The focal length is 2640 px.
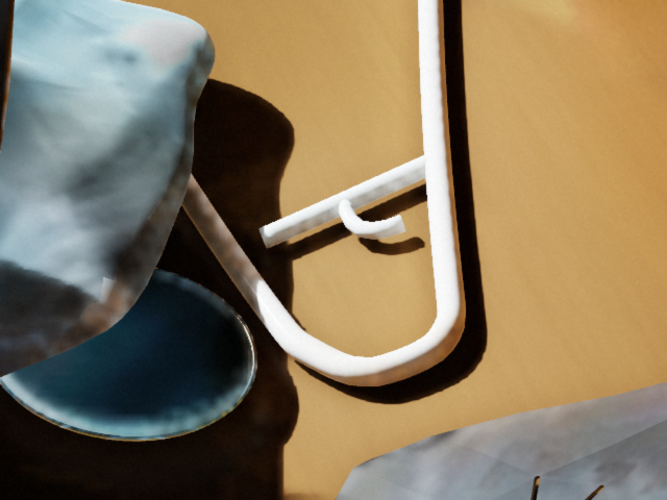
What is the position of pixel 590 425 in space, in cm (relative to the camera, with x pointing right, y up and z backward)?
(5.3, -3.6, -54.2)

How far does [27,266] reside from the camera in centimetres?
56.4

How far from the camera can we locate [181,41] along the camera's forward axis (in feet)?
2.114

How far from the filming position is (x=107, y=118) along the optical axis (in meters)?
0.612

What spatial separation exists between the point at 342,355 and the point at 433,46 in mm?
108

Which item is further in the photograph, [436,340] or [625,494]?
[436,340]

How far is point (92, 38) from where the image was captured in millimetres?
635

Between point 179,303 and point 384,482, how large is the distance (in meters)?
0.076

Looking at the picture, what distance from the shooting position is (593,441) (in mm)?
537

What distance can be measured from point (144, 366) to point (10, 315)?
5.5 centimetres

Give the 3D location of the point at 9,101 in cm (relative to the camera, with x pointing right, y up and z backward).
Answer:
(-7.3, 3.3, -59.3)

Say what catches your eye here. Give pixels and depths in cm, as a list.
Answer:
- white clothes hanger [450,275]: 60.2 cm

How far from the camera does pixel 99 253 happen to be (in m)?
0.573

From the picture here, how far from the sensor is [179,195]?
23.82 inches

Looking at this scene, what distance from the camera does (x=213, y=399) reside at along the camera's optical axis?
58.4 cm

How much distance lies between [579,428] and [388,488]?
44 mm

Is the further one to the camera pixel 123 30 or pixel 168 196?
pixel 123 30

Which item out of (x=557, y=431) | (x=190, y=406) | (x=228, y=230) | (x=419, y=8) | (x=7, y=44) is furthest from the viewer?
(x=419, y=8)
